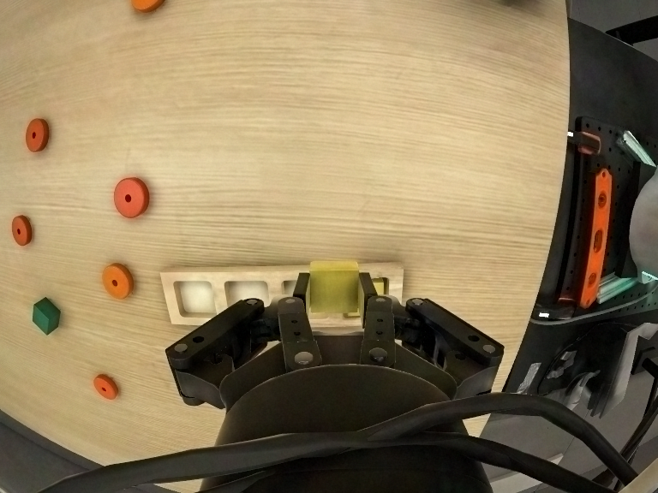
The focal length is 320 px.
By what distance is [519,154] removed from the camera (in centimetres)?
24.1

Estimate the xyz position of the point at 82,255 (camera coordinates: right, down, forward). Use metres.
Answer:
(-0.266, 0.010, 0.275)

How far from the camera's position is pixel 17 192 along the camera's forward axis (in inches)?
10.01

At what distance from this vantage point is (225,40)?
0.717 ft

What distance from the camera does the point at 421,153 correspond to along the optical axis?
0.802 ft

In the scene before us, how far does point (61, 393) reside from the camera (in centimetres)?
34.4

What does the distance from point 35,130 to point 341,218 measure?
34.2cm

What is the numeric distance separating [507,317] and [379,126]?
0.23 m

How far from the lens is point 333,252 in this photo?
269 mm

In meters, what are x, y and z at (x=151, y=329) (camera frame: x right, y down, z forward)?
(-0.189, 0.089, 0.297)

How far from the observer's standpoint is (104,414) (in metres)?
0.35

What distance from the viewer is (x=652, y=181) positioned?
27.8 centimetres

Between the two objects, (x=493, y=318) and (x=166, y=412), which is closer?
(x=493, y=318)

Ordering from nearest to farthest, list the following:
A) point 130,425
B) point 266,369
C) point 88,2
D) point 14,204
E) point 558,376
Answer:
point 266,369 → point 88,2 → point 14,204 → point 130,425 → point 558,376

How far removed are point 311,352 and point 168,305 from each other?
220mm

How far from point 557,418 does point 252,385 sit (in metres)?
0.09

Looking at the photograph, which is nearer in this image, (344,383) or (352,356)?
(344,383)
